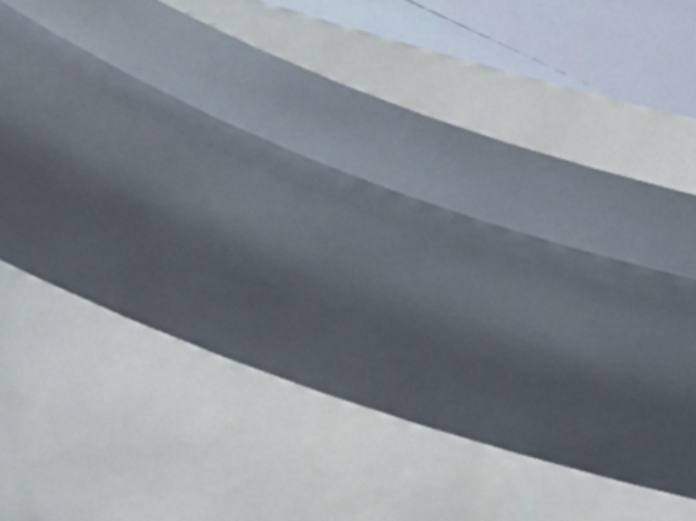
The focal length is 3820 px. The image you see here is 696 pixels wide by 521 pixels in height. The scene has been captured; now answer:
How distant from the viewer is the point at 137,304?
2.200 feet

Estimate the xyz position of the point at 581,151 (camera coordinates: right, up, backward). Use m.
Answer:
(0.069, 0.032, -1.122)

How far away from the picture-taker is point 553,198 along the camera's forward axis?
0.630 meters

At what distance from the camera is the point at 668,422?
649 mm

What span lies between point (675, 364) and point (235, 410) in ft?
1.572

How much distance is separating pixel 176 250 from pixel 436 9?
379mm

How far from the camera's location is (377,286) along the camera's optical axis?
64.5 centimetres

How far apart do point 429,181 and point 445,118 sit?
496 millimetres

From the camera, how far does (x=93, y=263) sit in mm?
669

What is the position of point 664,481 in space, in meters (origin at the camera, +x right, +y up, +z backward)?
(0.055, -0.038, -0.660)

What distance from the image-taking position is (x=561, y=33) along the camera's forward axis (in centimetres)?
28.0

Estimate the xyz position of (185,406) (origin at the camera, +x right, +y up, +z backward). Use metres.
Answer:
(-0.047, -0.042, -1.109)

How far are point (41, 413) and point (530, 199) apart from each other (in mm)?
498

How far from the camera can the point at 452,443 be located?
1.103 metres

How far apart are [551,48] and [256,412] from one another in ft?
2.727

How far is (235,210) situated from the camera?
646 mm

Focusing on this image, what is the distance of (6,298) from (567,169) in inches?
19.91

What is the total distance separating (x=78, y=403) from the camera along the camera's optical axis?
111.1 cm
